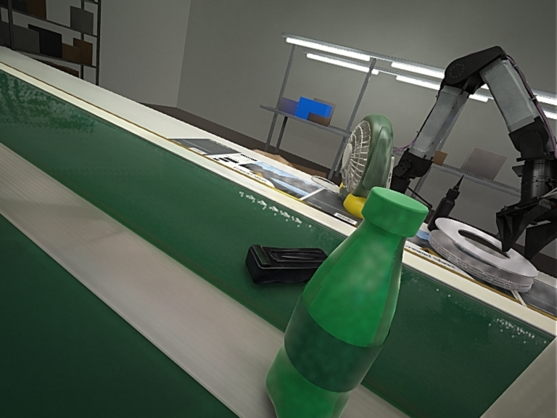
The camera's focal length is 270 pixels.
camera range gap the white ring at (512, 267) over pixel (388, 293)	367 millimetres
viewer distance to the green drink bottle at (332, 351)	146 millimetres
more remote of the green fan at (372, 138) and the small black case at (270, 265)	the green fan
viewer distance to pixel (328, 192)	752 millimetres
distance camera to pixel (93, 136)	622 millimetres
closer to viewer pixel (347, 223) vs pixel (183, 226)	pixel (183, 226)
pixel (242, 260) depth	351 millimetres
pixel (443, 116) z distance from camera	742 millimetres
